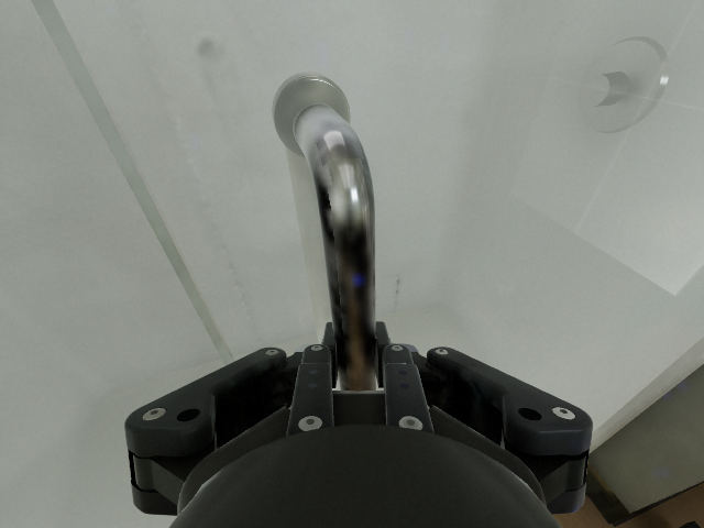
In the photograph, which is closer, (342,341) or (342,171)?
(342,171)

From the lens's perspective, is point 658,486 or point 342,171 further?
point 658,486

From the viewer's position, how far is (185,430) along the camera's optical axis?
82 millimetres

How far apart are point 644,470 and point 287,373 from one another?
3.604 ft

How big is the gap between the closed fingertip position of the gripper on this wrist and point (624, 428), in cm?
100.8

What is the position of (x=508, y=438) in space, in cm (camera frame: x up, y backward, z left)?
(-5.0, -8.8, -4.5)

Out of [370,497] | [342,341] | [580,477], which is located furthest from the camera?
[342,341]

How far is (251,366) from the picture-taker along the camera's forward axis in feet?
0.38

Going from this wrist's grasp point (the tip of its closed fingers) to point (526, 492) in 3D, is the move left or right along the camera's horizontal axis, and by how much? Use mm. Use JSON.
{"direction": "right", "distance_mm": 24}

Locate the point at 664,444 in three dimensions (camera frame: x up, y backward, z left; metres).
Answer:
(-0.416, -0.712, -0.719)

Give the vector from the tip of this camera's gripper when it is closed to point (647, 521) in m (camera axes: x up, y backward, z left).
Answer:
(-0.703, -0.715, -0.853)

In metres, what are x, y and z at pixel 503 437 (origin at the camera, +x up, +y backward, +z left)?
(-0.052, -0.093, -0.046)

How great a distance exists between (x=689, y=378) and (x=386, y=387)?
89.5 cm

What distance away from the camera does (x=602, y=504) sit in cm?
91.2

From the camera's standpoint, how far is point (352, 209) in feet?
0.35

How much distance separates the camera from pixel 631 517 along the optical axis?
90.4cm

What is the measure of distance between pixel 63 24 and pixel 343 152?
0.315ft

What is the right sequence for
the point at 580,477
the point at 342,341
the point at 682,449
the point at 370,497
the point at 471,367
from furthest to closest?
the point at 682,449
the point at 342,341
the point at 471,367
the point at 580,477
the point at 370,497

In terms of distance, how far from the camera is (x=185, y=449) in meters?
0.08

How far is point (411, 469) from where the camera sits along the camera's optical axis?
40mm

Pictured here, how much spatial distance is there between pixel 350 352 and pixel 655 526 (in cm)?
134.6

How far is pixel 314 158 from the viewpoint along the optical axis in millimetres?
107

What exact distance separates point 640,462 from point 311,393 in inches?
43.47

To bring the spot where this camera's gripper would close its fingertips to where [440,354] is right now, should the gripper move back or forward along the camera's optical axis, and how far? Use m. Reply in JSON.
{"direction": "back", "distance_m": 0.055}

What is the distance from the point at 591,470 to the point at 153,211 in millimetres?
1293

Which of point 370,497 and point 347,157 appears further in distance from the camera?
point 347,157

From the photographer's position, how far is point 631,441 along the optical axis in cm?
78.6
